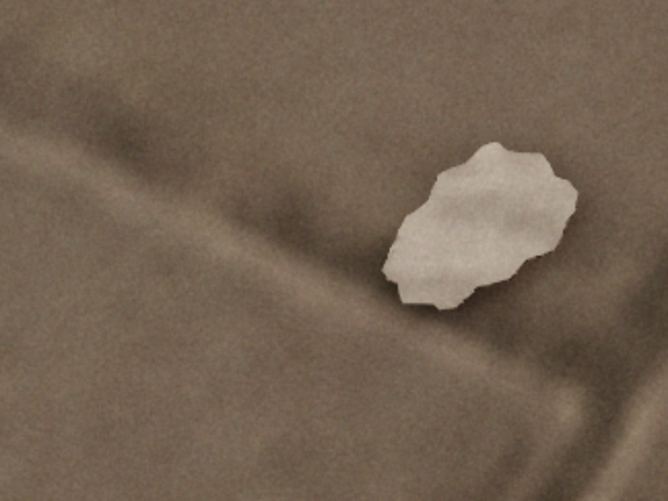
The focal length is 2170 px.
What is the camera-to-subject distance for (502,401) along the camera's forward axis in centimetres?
34.3

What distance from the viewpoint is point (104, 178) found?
1.225 feet

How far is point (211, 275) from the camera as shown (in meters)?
0.361

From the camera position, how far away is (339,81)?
37.9 cm

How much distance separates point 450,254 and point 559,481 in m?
0.043

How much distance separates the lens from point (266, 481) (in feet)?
1.114

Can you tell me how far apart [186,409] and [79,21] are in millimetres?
83

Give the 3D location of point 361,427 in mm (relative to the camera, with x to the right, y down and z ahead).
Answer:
(4, 28, 343)

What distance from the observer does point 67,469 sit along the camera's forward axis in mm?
344

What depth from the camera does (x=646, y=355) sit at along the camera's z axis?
0.345 metres

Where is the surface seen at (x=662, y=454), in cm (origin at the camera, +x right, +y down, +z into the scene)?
(5.0, 3.1, 33.5)

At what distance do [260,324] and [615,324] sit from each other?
0.057 meters

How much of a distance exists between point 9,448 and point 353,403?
56 millimetres

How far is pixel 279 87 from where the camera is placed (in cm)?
38.0

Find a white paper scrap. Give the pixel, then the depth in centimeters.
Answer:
[483, 234], 35.7 centimeters

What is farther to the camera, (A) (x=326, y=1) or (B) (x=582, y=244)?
(A) (x=326, y=1)
